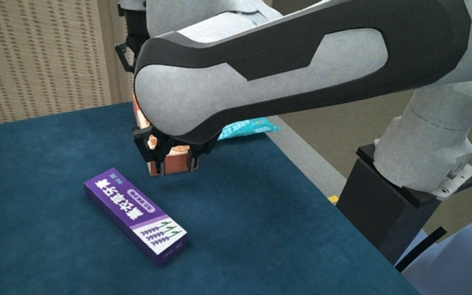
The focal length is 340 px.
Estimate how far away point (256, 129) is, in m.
0.739
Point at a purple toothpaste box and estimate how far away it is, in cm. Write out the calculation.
Position in the image: (157, 241)
Edge pixels: (119, 229), (149, 199)
Size in the image = √((149 - 119)² + (229 - 199)²) = 42 px
Real size ≈ 6.2 cm
Depth = focal length · real size / size in the image = 340 · 6.2 / 42 = 50.2 cm
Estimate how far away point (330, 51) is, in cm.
19.6
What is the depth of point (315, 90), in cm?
21.4
